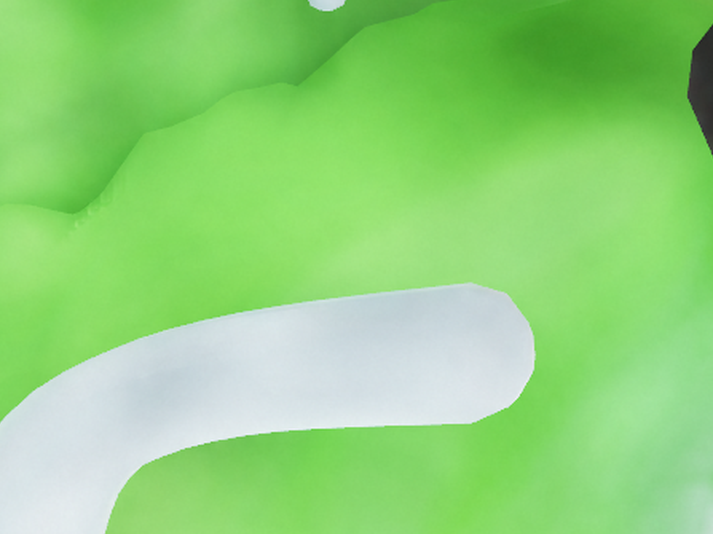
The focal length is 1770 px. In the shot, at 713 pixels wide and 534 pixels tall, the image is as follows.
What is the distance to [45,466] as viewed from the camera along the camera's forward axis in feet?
0.473

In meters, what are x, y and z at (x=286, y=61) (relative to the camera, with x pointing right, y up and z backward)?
(-0.009, 0.025, -0.218)

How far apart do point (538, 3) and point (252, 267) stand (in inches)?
2.53

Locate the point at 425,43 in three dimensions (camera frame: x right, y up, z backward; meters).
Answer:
(0.009, 0.028, -0.219)

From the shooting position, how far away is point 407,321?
13.7 cm

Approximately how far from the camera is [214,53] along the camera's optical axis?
0.210m

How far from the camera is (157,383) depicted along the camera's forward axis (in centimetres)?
14.2

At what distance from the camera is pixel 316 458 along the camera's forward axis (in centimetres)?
19.2

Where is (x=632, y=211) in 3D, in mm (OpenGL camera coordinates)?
(32, 7, -207)

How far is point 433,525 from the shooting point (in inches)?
7.86

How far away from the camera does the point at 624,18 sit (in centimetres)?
22.0

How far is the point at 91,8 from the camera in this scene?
0.653ft

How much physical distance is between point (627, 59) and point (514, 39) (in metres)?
0.014

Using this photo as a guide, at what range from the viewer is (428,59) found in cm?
21.7
